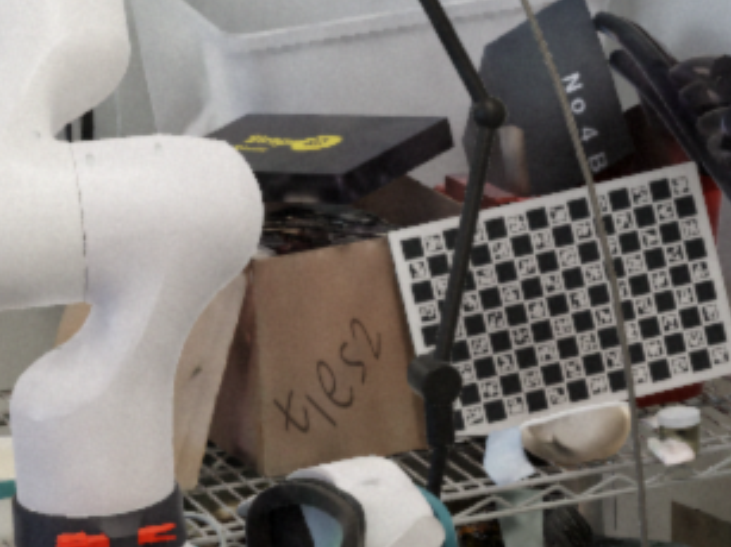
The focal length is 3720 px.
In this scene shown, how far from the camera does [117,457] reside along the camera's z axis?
2.533 m

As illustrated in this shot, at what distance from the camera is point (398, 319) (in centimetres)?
338.5

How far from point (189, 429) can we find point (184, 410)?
0.074 ft

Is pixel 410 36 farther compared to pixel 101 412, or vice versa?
pixel 410 36

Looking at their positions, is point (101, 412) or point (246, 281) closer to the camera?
point (101, 412)

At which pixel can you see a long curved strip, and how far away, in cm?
(517, 538), 331.3 cm

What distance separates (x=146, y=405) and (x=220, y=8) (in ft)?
5.427

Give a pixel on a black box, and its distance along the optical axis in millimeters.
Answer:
(370, 153), 3426 millimeters

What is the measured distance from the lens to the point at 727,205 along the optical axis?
3747mm

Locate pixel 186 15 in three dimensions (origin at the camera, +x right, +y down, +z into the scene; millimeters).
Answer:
(-185, -267, 3856)

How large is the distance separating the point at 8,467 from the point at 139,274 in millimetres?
861

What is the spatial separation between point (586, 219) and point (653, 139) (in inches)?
8.68

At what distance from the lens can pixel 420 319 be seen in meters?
3.347

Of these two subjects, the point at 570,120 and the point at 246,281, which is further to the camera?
the point at 246,281

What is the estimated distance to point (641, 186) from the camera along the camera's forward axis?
340.1 cm

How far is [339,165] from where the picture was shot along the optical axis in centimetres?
341.0

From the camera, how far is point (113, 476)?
253.5 centimetres

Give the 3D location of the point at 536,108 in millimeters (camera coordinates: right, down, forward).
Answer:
(165, -159, 3575)

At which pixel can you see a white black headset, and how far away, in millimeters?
(353, 538), 2605 millimeters

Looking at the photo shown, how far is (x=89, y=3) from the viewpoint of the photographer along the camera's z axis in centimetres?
256.1
